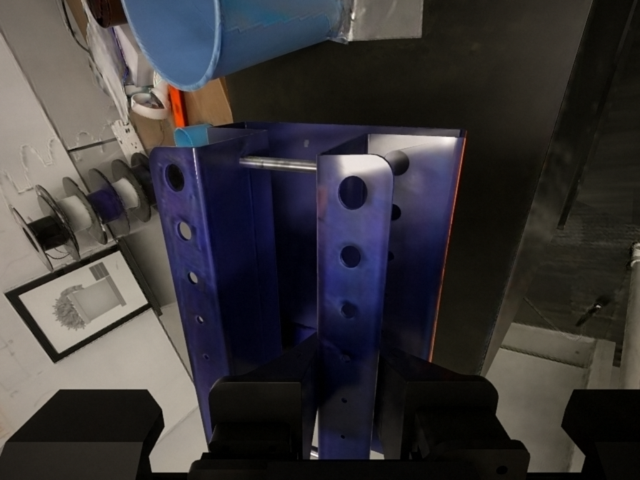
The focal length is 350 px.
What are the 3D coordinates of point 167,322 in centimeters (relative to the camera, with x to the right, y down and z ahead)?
(-60.0, 32.4, 136.3)

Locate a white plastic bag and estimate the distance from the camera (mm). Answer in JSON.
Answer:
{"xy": [110, 63], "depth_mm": 873}

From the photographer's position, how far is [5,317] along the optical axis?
3.332 ft

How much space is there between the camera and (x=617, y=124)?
924mm

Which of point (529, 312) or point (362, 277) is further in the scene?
point (529, 312)

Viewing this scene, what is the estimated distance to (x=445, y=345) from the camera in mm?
349

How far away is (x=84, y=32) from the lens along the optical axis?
1.069 meters

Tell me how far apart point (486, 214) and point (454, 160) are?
146mm

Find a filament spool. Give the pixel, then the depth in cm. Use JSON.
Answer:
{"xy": [129, 186], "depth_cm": 101.1}

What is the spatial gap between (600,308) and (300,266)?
1.352 m

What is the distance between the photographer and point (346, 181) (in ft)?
0.432

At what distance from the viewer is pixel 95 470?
8.1 cm

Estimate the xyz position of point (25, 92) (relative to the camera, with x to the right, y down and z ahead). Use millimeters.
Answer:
(-867, -436, 1020)

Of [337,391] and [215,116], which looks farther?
[215,116]

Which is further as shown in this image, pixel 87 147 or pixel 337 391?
pixel 87 147

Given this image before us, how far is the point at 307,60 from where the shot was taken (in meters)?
0.301

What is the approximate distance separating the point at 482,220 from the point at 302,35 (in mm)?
185

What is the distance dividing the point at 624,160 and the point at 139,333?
1.644 metres

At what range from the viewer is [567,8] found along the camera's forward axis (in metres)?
0.182
